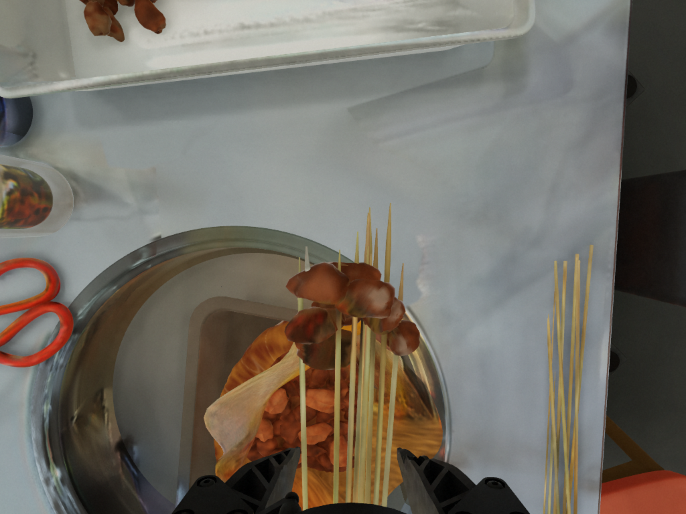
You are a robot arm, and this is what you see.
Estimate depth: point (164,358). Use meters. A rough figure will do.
0.43 meters
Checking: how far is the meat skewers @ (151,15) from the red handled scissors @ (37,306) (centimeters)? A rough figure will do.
27 centimeters
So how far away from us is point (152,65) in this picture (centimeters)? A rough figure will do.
33 centimeters
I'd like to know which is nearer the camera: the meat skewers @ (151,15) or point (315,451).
The meat skewers @ (151,15)
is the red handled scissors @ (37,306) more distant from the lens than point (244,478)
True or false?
True
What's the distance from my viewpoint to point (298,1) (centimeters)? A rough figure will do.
32 centimeters
